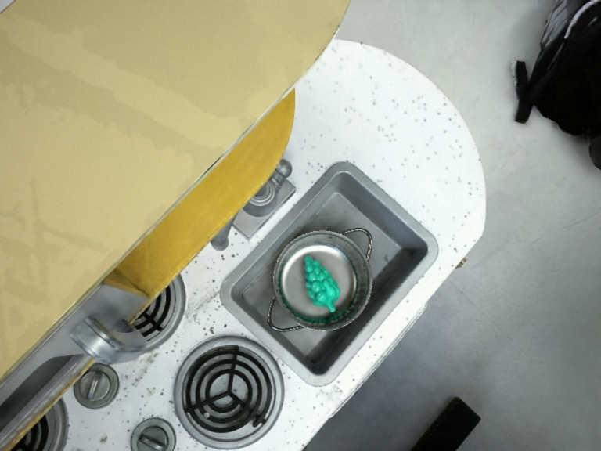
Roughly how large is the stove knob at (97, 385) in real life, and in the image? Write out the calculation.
Real size ≈ 3.7 cm
Opposite edges: (79, 385), (110, 385)
Size in pixels = 110 - 79 = 31 px
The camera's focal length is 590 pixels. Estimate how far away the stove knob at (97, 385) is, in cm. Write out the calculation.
Depth = focal length * real size / size in pixels = 590 * 3.7 / 31 = 70.4 cm
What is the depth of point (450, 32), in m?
1.463
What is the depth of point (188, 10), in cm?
35.6
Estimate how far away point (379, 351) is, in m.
0.749
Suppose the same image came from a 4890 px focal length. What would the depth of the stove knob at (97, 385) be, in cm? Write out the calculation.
Depth = focal length * real size / size in pixels = 4890 * 3.7 / 31 = 583.6 cm
